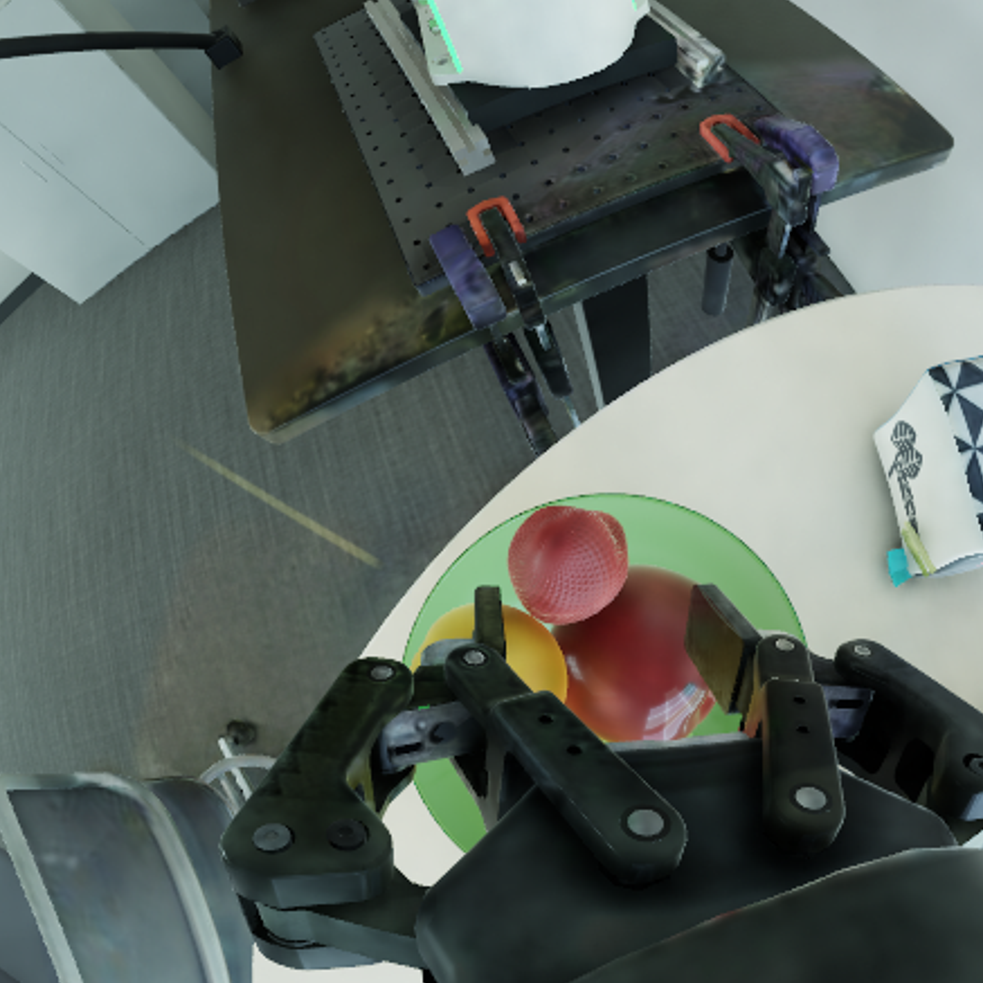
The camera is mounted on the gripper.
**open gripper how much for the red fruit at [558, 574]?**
4.2 cm or so.

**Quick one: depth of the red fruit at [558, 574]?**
That's 19.5 cm.

